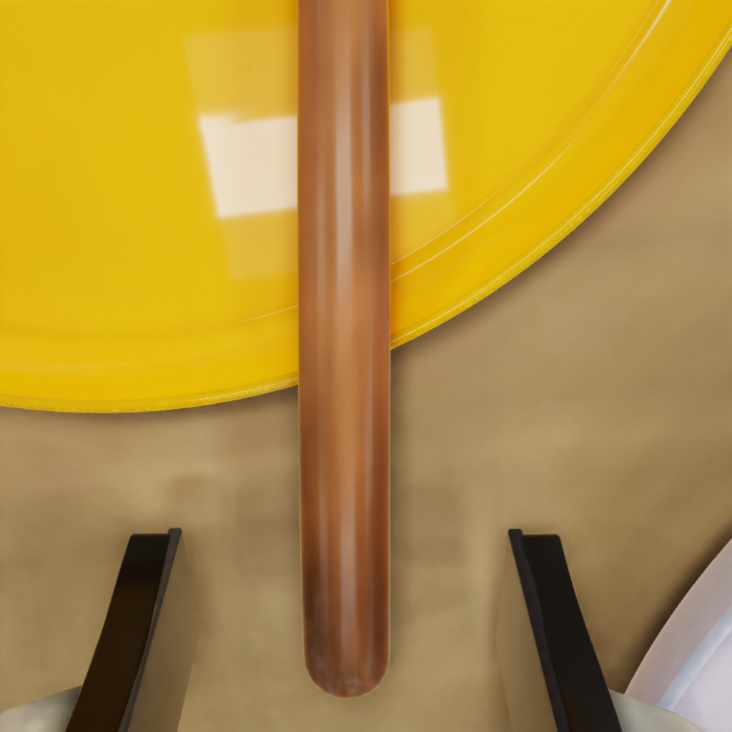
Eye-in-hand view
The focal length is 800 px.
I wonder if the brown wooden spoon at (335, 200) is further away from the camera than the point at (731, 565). No
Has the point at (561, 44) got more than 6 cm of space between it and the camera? Yes
